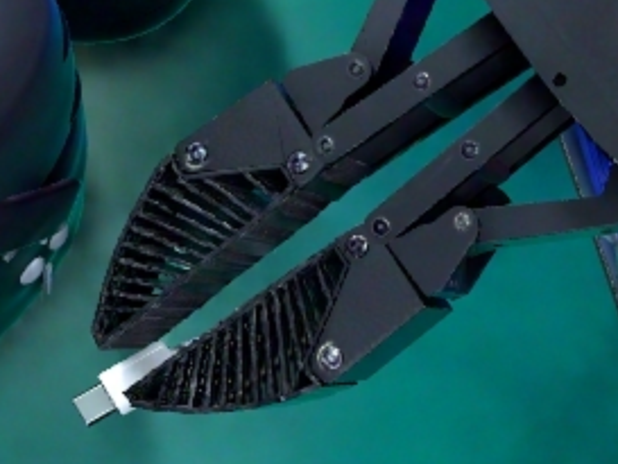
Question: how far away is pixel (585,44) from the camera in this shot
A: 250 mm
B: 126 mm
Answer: A: 250 mm

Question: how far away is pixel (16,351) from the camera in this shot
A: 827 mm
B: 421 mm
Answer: B: 421 mm

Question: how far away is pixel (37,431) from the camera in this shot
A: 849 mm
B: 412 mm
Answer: B: 412 mm

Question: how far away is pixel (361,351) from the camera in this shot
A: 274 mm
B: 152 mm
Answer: A: 274 mm

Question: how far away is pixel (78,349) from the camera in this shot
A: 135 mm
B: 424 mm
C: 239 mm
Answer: B: 424 mm

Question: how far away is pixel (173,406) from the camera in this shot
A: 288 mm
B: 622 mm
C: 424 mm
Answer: A: 288 mm

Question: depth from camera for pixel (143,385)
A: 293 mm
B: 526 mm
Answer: A: 293 mm

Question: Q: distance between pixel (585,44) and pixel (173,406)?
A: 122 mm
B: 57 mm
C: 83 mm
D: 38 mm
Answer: A: 122 mm

